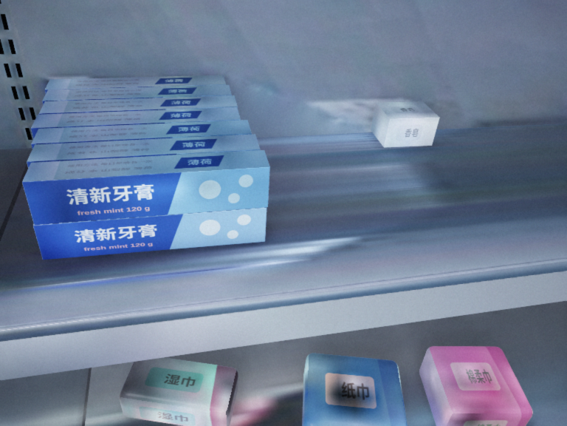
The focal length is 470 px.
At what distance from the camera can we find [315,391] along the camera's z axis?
0.669 meters

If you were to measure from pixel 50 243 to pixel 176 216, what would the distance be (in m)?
0.105

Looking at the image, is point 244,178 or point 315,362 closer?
point 244,178

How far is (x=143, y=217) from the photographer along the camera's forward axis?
1.291 ft

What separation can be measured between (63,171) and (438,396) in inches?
23.30

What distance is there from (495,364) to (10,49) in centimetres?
75.8

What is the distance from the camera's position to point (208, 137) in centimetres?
42.7

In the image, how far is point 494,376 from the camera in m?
0.696

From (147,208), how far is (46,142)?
0.355 feet

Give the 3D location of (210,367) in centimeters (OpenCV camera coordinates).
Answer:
(-10.7, 22.8, 69.5)

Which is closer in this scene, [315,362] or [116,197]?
[116,197]

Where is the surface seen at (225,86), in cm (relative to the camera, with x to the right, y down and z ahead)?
(-6.5, -14.1, 52.7)

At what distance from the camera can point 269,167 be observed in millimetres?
391

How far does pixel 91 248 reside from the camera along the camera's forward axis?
40.0 centimetres

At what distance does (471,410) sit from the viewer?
65.1 cm

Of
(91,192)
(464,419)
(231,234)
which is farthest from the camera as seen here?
(464,419)

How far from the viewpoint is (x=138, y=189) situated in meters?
0.378
